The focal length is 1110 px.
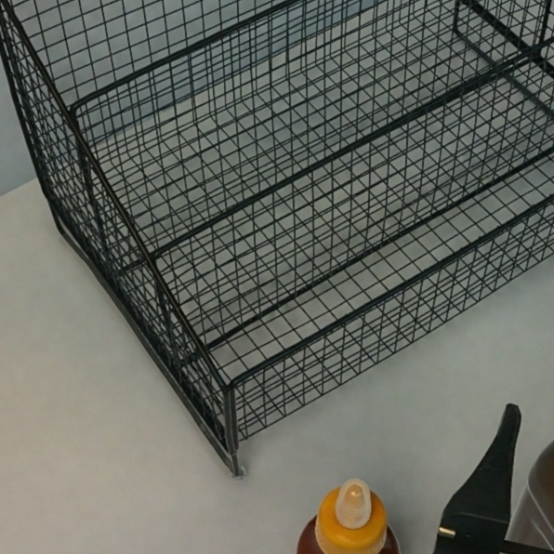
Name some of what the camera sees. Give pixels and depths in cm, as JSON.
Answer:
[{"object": "black wire rack", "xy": [134, 319], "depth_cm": 66.8}]

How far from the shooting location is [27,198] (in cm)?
77.9

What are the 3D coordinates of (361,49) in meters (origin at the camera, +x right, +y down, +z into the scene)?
(0.065, -0.176, 0.858)

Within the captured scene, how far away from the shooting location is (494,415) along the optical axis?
67.9 cm

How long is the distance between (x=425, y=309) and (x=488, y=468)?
291mm

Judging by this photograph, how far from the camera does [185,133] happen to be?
812 mm

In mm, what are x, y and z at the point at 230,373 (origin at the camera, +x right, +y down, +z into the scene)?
(-29, 60, 698)

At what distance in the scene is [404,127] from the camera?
31.98 inches

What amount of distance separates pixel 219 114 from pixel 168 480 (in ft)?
0.956

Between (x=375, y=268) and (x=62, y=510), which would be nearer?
(x=62, y=510)

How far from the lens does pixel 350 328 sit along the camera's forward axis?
2.346 feet

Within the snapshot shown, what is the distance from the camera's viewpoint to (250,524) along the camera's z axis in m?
0.641

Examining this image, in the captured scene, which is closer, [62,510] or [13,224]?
[62,510]

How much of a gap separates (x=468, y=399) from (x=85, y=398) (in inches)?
9.33

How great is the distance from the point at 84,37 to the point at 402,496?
13.99 inches

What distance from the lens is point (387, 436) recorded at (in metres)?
0.672

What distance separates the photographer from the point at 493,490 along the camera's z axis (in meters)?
0.425

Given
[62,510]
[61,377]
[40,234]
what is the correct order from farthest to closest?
1. [40,234]
2. [61,377]
3. [62,510]
